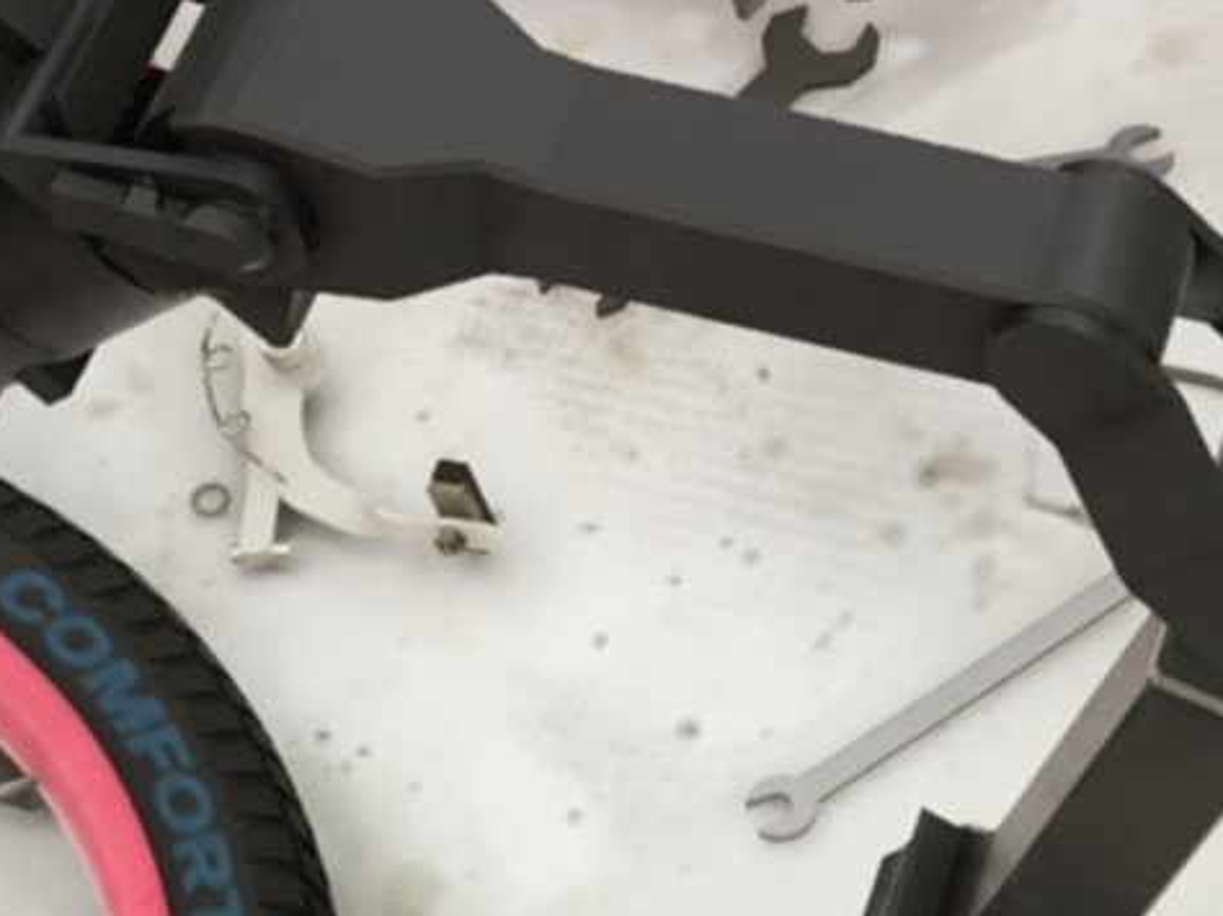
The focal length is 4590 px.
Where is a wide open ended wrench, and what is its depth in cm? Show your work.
Position in the image: (803, 70)
Opposite edges: (761, 47), (858, 78)
Size in the image = √((858 − 761)² + (78 − 47)²) = 102 px
True size ≈ 3.8 cm
Depth = focal length × true size ÷ size in the image = 4590 × 3.8 ÷ 102 = 171.0 cm
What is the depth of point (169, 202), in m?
1.00
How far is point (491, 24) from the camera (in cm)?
102.4
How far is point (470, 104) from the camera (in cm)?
100.8
